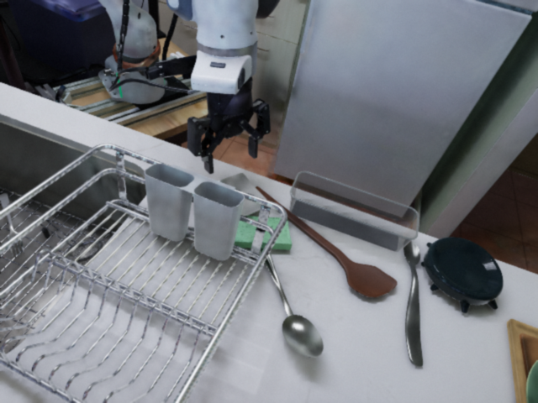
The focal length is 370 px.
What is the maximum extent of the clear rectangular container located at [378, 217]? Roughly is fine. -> 24 cm
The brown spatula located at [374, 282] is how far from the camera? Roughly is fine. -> 62 cm
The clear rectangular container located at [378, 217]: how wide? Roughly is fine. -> 9 cm
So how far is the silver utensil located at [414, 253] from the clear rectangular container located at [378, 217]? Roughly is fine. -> 9 cm
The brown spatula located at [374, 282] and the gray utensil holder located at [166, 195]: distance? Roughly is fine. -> 37 cm
